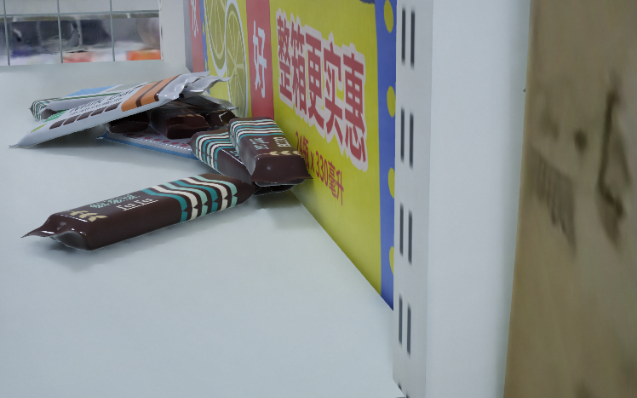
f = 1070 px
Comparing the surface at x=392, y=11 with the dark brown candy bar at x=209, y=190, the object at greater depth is the dark brown candy bar at x=209, y=190.
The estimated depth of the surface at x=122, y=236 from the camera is fifty-five centimetres.
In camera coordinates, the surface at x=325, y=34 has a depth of fifty-three centimetres.
